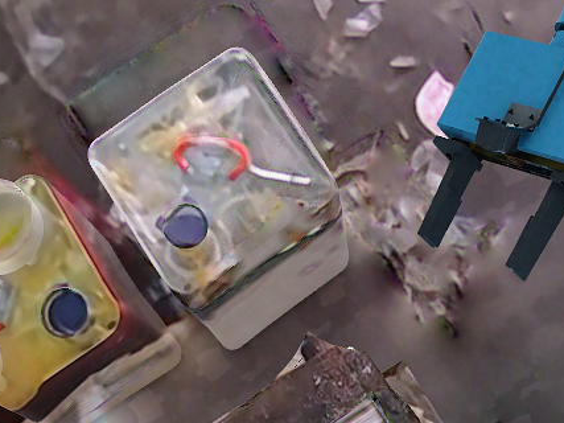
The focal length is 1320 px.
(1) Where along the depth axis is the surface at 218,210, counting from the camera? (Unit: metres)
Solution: I'd estimate 1.61 m.
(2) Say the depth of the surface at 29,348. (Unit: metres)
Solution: 1.60 m or so.
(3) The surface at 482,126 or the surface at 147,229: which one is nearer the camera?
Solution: The surface at 482,126 is nearer the lens.
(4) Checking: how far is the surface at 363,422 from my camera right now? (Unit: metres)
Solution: Looks like 0.94 m.
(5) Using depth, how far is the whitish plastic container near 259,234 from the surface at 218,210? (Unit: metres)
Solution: I get 0.06 m.
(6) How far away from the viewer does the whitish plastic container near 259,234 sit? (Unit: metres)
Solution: 1.60 m, roughly.
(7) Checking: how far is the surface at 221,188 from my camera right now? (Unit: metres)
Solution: The surface at 221,188 sits about 1.62 m away.
